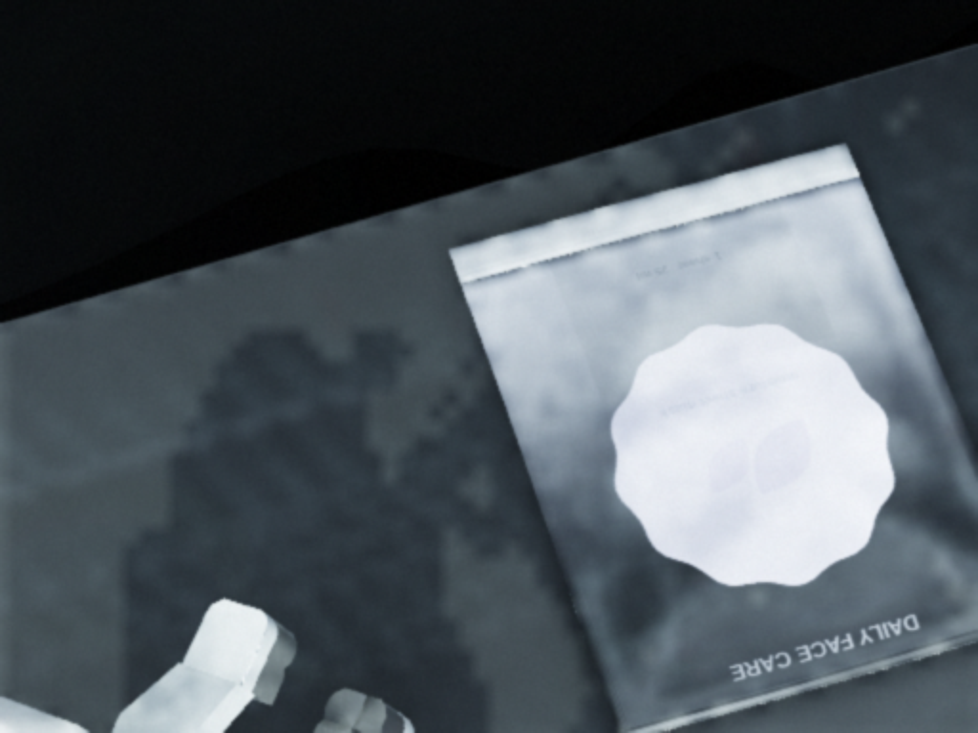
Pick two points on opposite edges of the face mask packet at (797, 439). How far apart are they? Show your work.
Physical size ≈ 13.3 cm
Endpoints: (542, 515), (951, 394)
Apparent size = √((951 - 542)² + (515 - 394)²) = 427 px
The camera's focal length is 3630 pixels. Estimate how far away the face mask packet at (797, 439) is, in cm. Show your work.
Depth = focal length × physical size / apparent size = 3630 × 13.3 / 427 = 113.1 cm
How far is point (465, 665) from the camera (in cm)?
107.8
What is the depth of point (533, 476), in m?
1.100
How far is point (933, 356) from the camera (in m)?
1.123
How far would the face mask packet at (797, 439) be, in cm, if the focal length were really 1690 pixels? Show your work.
Depth = focal length × physical size / apparent size = 1690 × 13.3 / 427 = 52.6 cm
